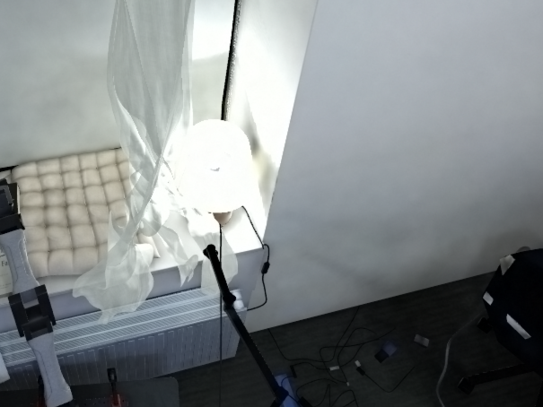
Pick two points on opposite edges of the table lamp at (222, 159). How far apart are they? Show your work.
True size ≈ 27.7 cm
Opposite edges: (192, 206), (242, 130)
Size in the image = sqrt((242 - 192)^2 + (206 - 130)^2) = 91 px
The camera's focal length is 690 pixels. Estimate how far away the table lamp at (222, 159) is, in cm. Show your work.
Depth = focal length * true size / size in the image = 690 * 27.7 / 91 = 210.0 cm
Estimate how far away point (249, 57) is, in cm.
204.1
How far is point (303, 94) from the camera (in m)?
1.716
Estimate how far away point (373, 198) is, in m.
2.240
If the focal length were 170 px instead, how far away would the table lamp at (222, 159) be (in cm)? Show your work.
Depth = focal length * true size / size in the image = 170 * 27.7 / 91 = 51.7 cm
